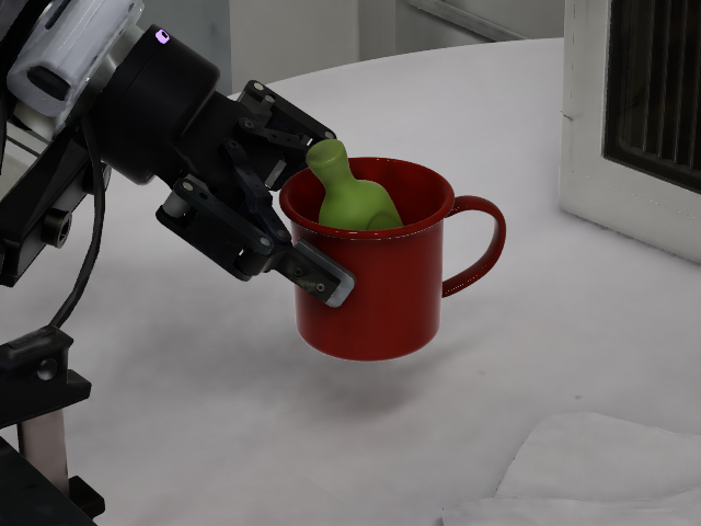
Input: Which has more distance from the camera: pixel 406,151 or pixel 266,160? Format: JSON
Output: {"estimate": "pixel 406,151"}
Input: What distance is pixel 129,7 from the camera at? I need it in m. Format: JSON
Output: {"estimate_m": 1.25}
Input: distance camera pixel 507,7
I need it in m. Format: JSON
Output: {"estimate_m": 2.18}
Input: Determine the distance from pixel 129,7 to pixel 53,145. I need it in m. Format: JSON
Output: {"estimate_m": 0.10}
Input: How far would I have to move to get from pixel 507,7 to pixel 406,151 in a straight line? I need it in m. Format: JSON
Output: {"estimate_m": 0.53}
Input: Pixel 435,400 vs pixel 483,78: is the first one nearer the camera? Format: JSON
Output: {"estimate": true}
Input: How far off is pixel 53,145 from whoever took this picture? I need it in m. Format: JSON
Output: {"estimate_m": 1.32}
Input: distance from pixel 483,78 to pixel 266,160? I need it in m. Format: JSON
Output: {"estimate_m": 0.47}
